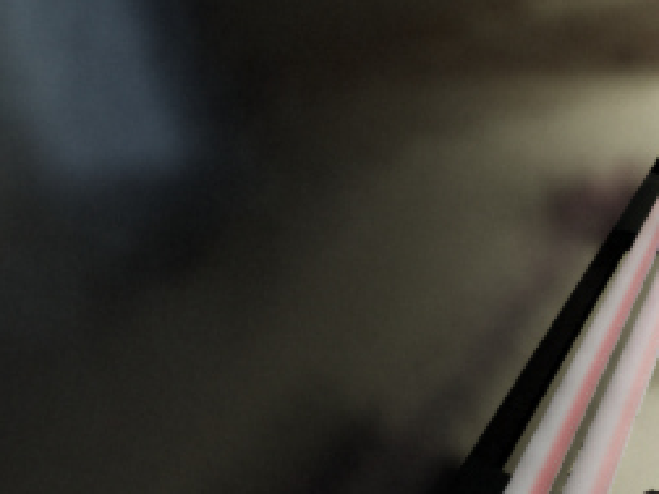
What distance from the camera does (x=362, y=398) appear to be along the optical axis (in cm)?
6.6

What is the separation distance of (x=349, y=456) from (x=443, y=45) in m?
0.053

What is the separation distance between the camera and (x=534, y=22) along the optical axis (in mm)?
94

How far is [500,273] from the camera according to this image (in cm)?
9.3

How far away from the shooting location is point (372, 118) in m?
0.062

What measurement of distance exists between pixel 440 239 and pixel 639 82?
11.4 centimetres

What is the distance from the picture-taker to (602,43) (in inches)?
4.91

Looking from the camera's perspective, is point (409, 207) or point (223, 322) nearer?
point (223, 322)

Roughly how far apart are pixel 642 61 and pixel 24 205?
167 millimetres

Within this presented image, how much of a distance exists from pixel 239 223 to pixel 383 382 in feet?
0.102

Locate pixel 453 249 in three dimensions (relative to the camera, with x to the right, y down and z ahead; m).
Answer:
(0.018, 0.000, 0.080)

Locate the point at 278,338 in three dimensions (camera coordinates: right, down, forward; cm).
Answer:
(-0.5, 0.9, 5.4)

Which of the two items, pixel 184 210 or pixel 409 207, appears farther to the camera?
pixel 409 207

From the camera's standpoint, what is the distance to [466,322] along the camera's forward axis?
0.280ft

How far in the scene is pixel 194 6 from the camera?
4.3 centimetres

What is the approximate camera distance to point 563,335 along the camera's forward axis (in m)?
0.134

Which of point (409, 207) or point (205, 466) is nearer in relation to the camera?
point (205, 466)

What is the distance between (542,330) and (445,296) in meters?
0.042

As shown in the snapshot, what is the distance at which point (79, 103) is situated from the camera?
37 mm

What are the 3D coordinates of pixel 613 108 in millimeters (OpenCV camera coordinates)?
(70, -34, 136)
